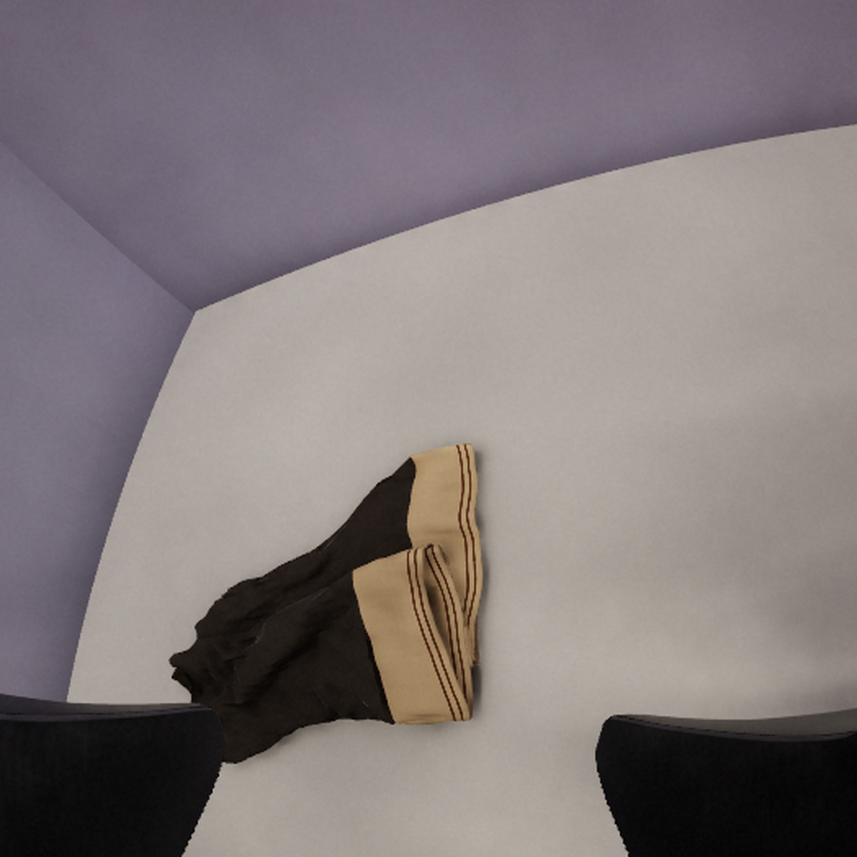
I need to point straight at the point at 844,197. How much left/right, how much up/down?
a: right: 29.1 cm and up: 15.4 cm
b: left: 29.1 cm and up: 15.4 cm
c: left: 29.1 cm and down: 15.4 cm
d: right: 29.1 cm and down: 15.4 cm
-> a
how far from the dark grey underwear at 257,646 are the gripper tips right now
a: 25.2 cm
b: 16.6 cm
-> a
Along the approach direction, how far must the gripper still advance to reach the point at 844,197?
a: 93.7 cm
b: 20.0 cm
c: 43.3 cm
-> b
How far from the tips of my gripper is the point at 522,210?
a: 39.8 cm
b: 20.4 cm
c: 151.2 cm
d: 77.5 cm
-> a
how far left or right do the fingers have to go to be in line with the point at 365,818
a: right: 3.2 cm
b: left: 3.2 cm
-> b
